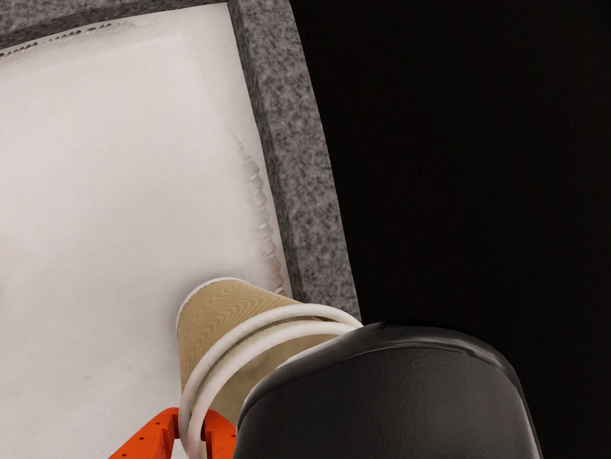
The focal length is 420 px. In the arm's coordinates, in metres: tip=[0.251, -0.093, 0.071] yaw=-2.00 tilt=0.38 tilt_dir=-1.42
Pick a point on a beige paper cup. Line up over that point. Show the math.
Beige paper cup: at (210, 308)
Going straight down, the gripper lands at: (195, 364)
Error right in the image ≈ 0.003 m
Error up in the image ≈ 0.034 m
Image right, in the arm's axes = (cos(yaw), sin(yaw)) = (cos(-2.00), sin(-2.00)) = (-0.416, -0.909)
Image up, in the arm's axes = (-sin(yaw), cos(yaw)) = (0.909, -0.416)
Move = error right × image right + error up × image up = 0.003 × (-0.416, -0.909) + 0.034 × (0.909, -0.416) = (0.030, -0.017) m
Target = tip + move = (0.251, -0.093) + (0.030, -0.017) = (0.281, -0.110) m
Distance to move = √(0.030² + (-0.017)²) = 0.034 m
Lined up before moving (within 0.02 m)? 0.034 ≥ 0.02, so no
